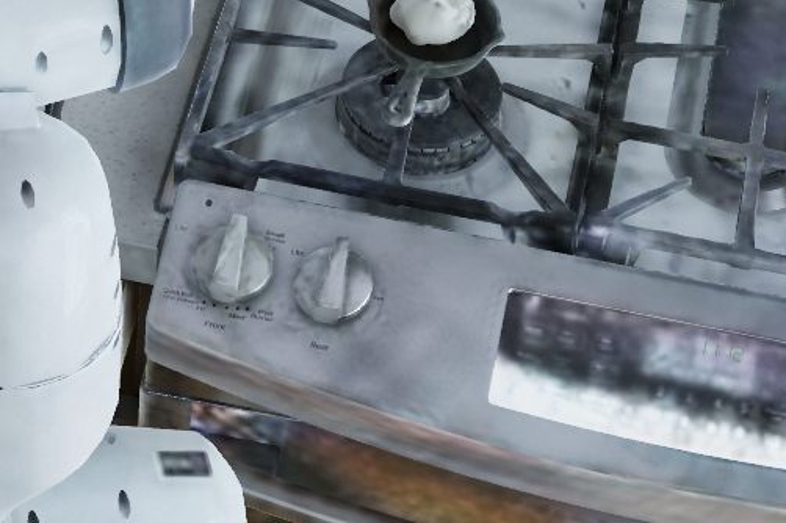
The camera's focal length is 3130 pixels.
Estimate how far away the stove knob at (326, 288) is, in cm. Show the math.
True span ≈ 5.3 cm
Endpoints: (299, 305), (367, 263)
Apparent span = √((367 − 299)² + (305 − 263)²) = 80 px
Depth = focal length × true span / apparent span = 3130 × 5.3 / 80 = 207.4 cm
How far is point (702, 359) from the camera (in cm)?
207.9
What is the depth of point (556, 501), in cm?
216.9
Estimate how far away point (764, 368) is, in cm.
207.9
